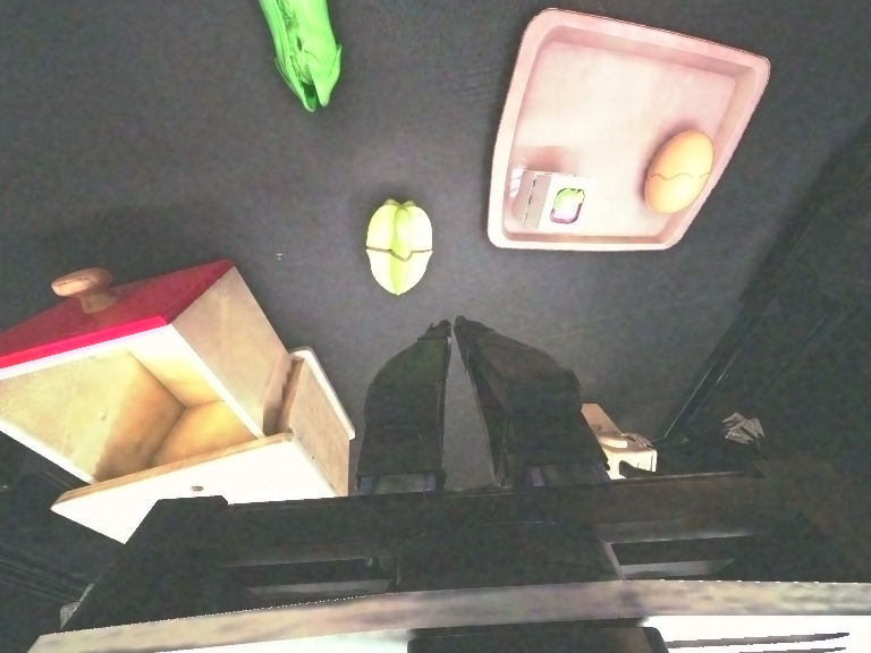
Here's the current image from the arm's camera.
How far forward of the tool tip is the green star fruit @ <412, 226>, along the tool axis? Use a full sentence. Answer: For the fingertips to be even with the green star fruit @ <412, 226>, the arm must advance 3.4 inches.
How far forward of the tool tip is the toy sushi roll @ <572, 197>, along the tool axis? Use a full sentence. Answer: For the fingertips to be even with the toy sushi roll @ <572, 197>, the arm must advance 3.8 inches.
How far forward of the tool tip is the spot at <743, 34>, along the tool axis? Use a full sentence. Answer: For the fingertips to be even with the spot at <743, 34>, the arm must advance 6.7 inches.
How far forward of the tool tip is the spot at <163, 350>, along the tool axis? Use a full sentence. Answer: For the fingertips to be even with the spot at <163, 350>, the arm must advance 2.6 inches.
How far forward of the tool tip is the spot at <355, 81>, along the tool axis? Use a full sentence. Answer: For the fingertips to be even with the spot at <355, 81>, the arm must advance 4.6 inches.
left/right distance from the fingertips to the toy sushi roll @ <572, 197>
Use a full sentence. Answer: To be in line with the toy sushi roll @ <572, 197>, the fingertips should slide 3.7 inches right.
